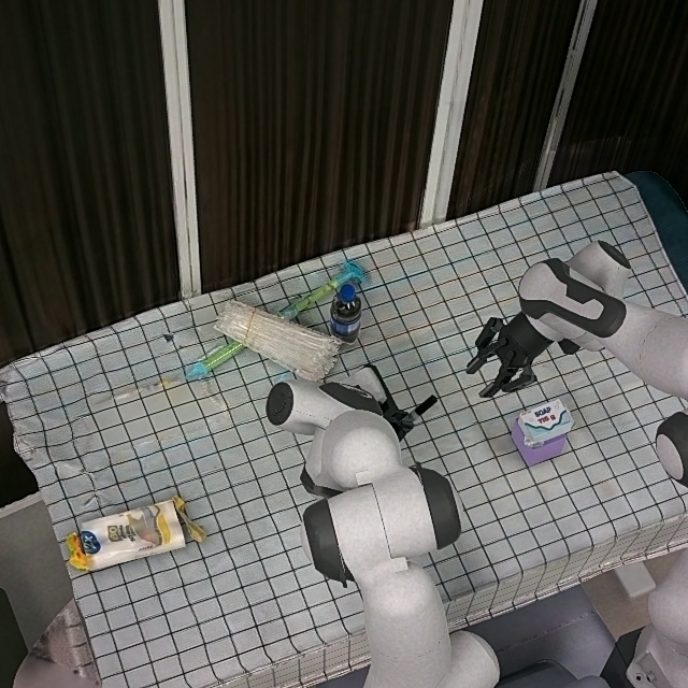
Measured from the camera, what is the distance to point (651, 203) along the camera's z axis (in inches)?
127.87

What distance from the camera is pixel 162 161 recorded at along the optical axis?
2.767 meters

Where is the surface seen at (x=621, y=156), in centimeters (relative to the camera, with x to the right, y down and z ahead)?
(63.6, -42.9, 373.6)

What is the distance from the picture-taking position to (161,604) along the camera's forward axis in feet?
9.107

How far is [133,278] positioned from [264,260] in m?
0.287

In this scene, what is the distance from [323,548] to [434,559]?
727 millimetres

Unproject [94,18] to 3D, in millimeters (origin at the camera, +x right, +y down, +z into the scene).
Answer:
(-368, -479, 2403)

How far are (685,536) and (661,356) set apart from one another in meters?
0.824

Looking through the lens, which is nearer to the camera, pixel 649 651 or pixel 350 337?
pixel 649 651

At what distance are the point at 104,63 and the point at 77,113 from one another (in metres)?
0.104

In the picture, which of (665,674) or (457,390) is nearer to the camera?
(665,674)

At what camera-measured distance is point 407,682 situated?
2224 mm

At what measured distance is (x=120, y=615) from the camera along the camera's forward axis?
276.3 cm

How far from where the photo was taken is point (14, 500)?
3.474 metres

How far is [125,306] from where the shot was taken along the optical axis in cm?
307.2

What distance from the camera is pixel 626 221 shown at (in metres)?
3.221
